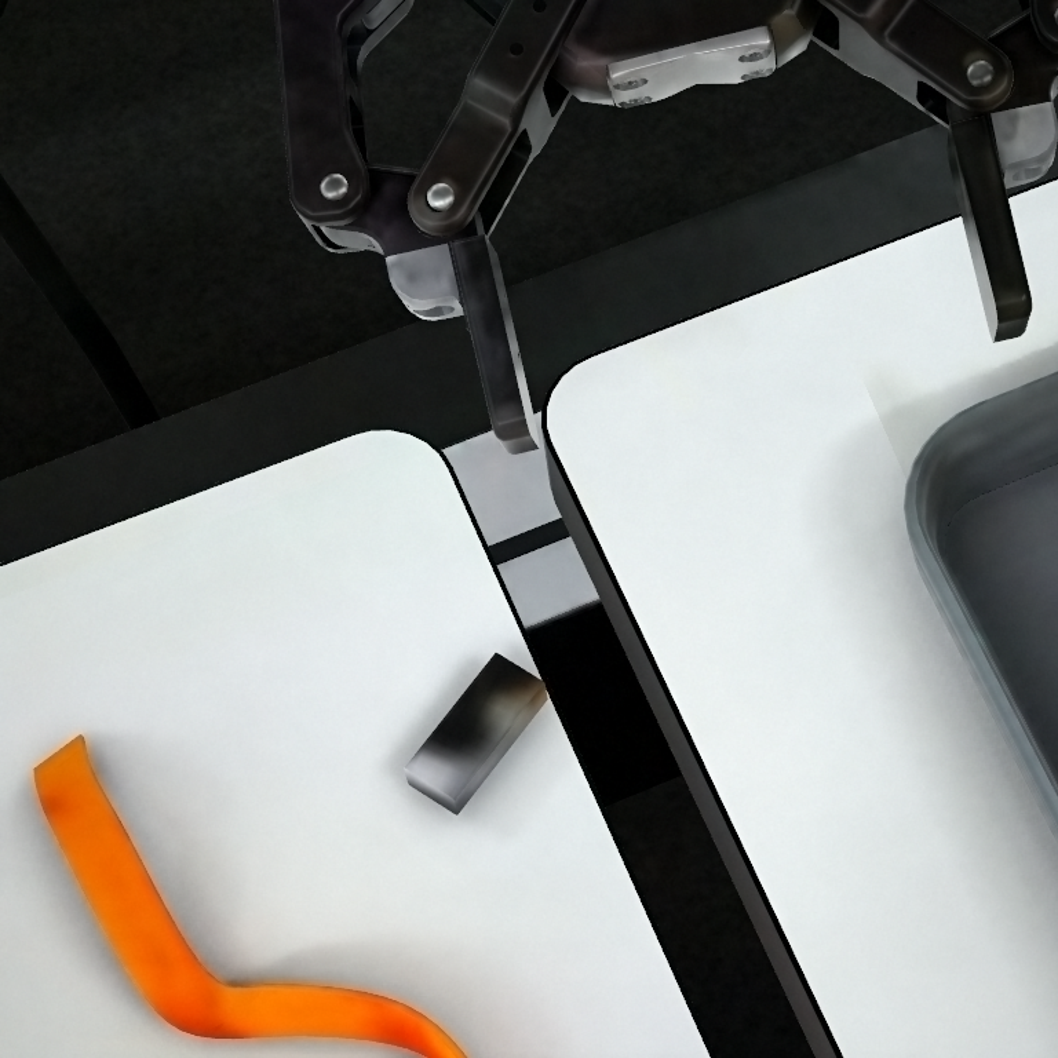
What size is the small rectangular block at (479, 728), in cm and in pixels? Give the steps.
Actual span ≈ 3.3 cm
Edge pixels: (427, 796), (526, 669)
Apparent span = sqrt((526 - 427)^2 + (796 - 669)^2) = 161 px
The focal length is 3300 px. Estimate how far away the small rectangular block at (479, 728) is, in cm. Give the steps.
Distance = focal length * actual span / apparent span = 3300 * 3.3 / 161 = 67.6 cm
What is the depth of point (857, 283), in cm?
73.2
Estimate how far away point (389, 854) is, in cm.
68.0
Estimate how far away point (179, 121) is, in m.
1.690
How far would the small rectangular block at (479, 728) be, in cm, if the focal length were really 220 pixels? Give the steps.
Distance = focal length * actual span / apparent span = 220 * 3.3 / 161 = 4.5 cm
